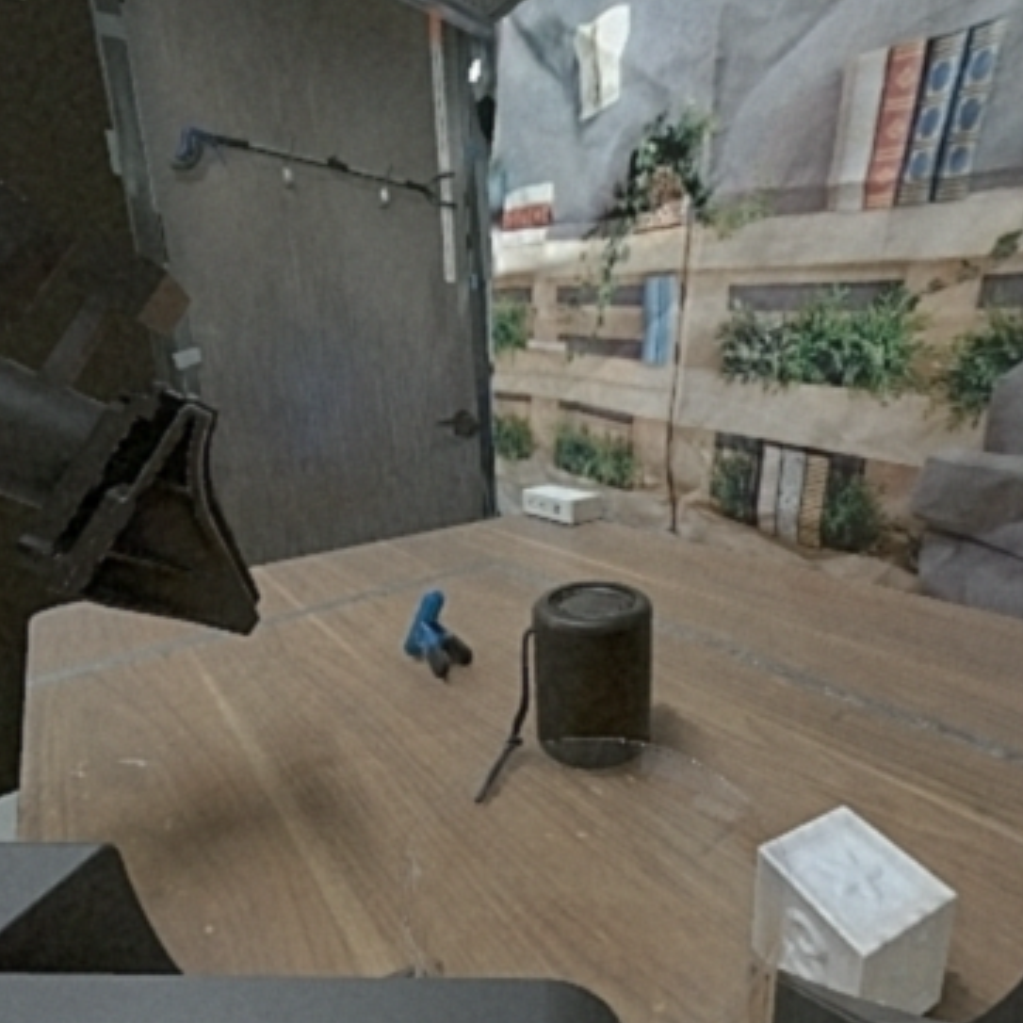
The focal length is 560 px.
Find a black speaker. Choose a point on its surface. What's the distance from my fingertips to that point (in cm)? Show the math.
Where the fingertips would meet: at (591, 975), depth ~ 12.8 cm
Black speaker: at (617, 651), depth ~ 34.0 cm
Ahead = object depth - fingertip depth = 34.0 - 12.8 = 21.2 cm
Right of the fingertips ~ 1.4 cm
Down from the fingertips ~ -2.4 cm
Distance = sqrt(ahead**2 + right**2 + down**2) = sqrt(21.2**2 + 1.4**2 + (-2.4)**2) = 21.4 cm
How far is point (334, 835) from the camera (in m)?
0.31
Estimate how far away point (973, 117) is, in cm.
52.4
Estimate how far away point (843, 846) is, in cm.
23.6
